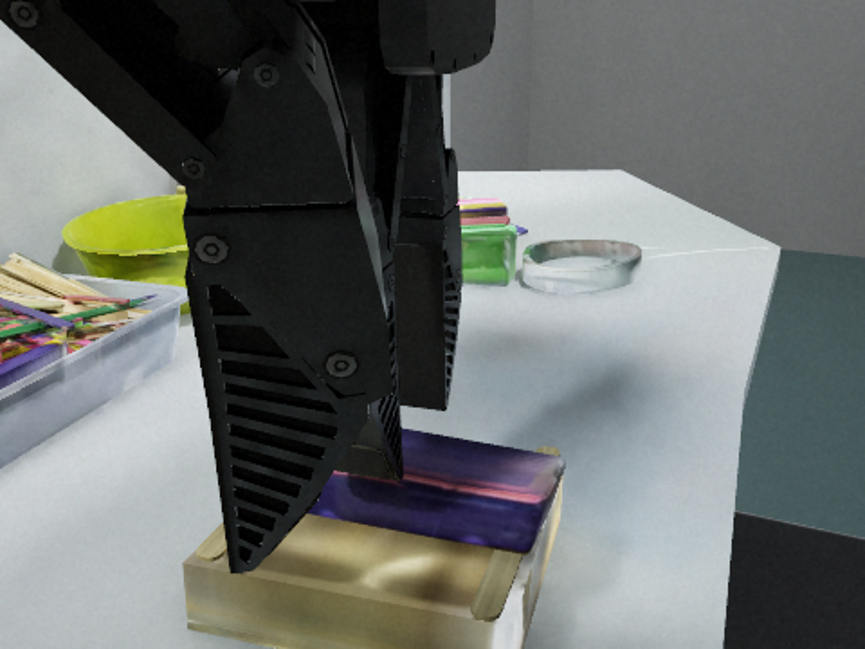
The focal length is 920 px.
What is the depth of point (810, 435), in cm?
134.2
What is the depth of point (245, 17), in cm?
11.3
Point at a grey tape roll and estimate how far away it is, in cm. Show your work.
Position in the image: (602, 282)
Opposite edges: (523, 266), (641, 266)
Size in the image = 641 − 523 = 118 px
Physical size ≈ 8.3 cm
Depth = focal length × physical size ÷ size in the image = 920 × 8.3 ÷ 118 = 64.7 cm
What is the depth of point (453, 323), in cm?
35.4
